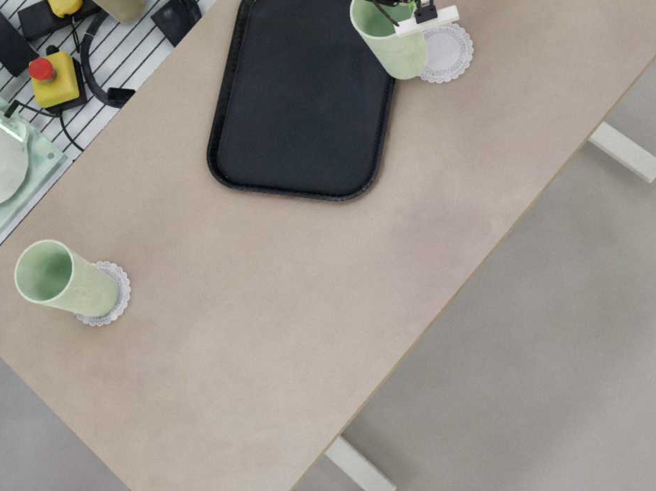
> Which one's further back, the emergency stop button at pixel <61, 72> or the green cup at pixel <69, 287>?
The emergency stop button.
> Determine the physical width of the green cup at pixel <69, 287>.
0.3 feet.
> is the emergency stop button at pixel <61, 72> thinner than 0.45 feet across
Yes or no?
Yes.
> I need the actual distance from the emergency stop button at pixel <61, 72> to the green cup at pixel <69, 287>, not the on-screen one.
1.7 feet.
